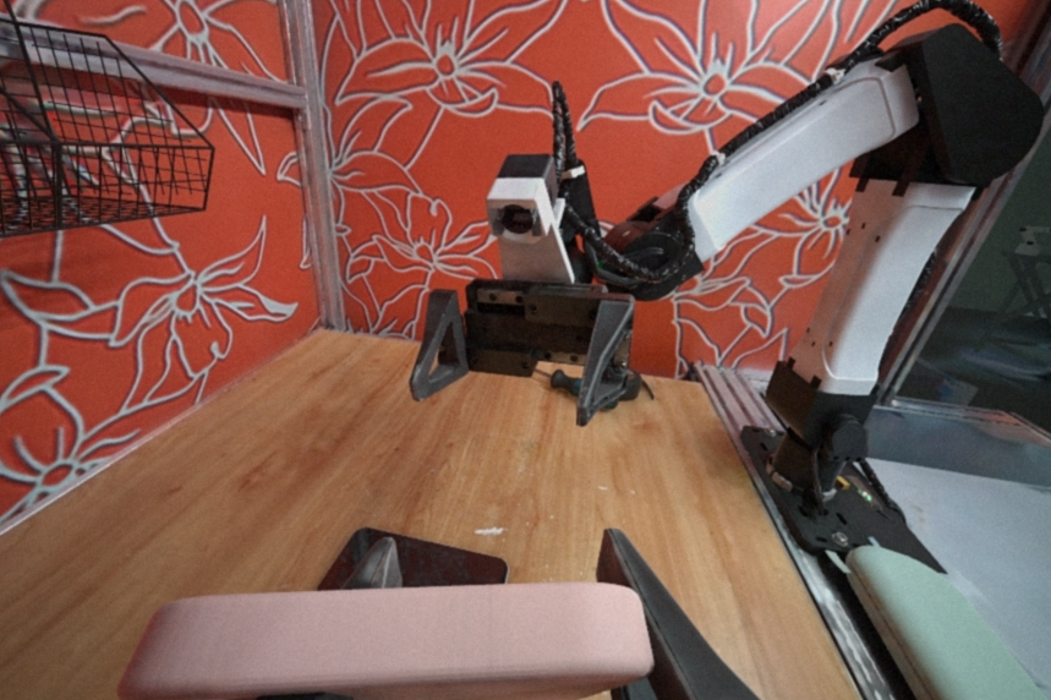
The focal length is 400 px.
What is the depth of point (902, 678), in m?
0.308
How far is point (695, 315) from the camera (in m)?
0.741
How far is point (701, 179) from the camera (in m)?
0.312
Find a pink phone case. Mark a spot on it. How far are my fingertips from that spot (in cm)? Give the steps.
Where the fingertips would meet: at (500, 564), depth: about 8.9 cm
Pink phone case: at (432, 667), depth: about 5.0 cm
Ahead = object depth - fingertip depth = 5.0 - 8.9 = -3.9 cm
Right of the fingertips: about -0.7 cm
Down from the fingertips: about -0.8 cm
Straight-line distance = sqrt(ahead^2 + right^2 + down^2) = sqrt((-3.9)^2 + (-0.7)^2 + (-0.8)^2) = 4.0 cm
